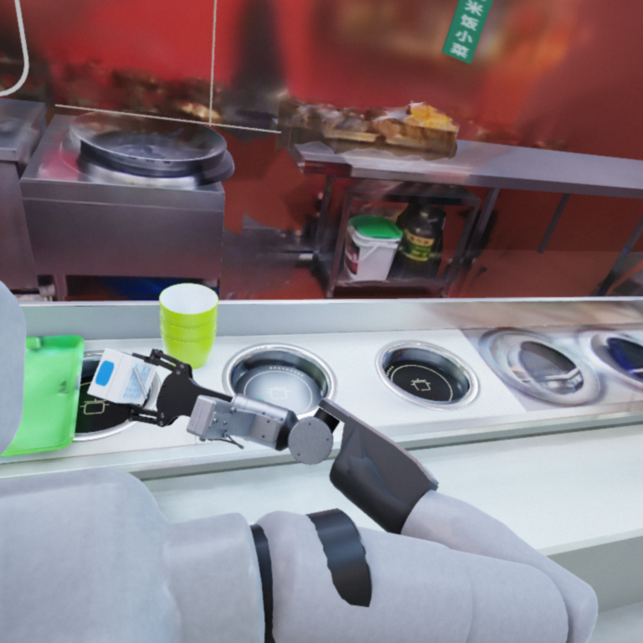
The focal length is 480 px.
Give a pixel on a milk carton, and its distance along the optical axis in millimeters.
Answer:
(125,381), 617 millimeters

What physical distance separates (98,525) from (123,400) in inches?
14.20

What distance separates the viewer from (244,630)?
0.971ft

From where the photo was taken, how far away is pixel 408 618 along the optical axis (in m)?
0.35

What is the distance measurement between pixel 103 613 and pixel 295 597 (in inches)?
4.55

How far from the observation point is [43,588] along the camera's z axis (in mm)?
260

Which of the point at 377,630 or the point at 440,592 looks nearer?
the point at 377,630

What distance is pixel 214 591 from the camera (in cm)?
29.6

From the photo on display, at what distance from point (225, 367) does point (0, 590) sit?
2.383 feet

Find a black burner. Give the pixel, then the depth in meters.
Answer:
(412, 365), 1.162 meters

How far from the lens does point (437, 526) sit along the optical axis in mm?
519

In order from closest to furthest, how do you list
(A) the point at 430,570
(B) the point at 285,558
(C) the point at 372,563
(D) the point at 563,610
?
(B) the point at 285,558 < (C) the point at 372,563 < (A) the point at 430,570 < (D) the point at 563,610

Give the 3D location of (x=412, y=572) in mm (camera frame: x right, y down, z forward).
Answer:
(69, 190, 364)

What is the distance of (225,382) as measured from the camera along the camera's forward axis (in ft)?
3.10

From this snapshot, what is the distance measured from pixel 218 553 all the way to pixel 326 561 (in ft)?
0.24

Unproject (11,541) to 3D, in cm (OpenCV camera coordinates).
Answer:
(-17.9, 12.7, 27.7)

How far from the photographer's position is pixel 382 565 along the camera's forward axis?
0.35 meters

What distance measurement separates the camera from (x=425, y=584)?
364mm

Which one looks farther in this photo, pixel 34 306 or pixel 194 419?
pixel 34 306
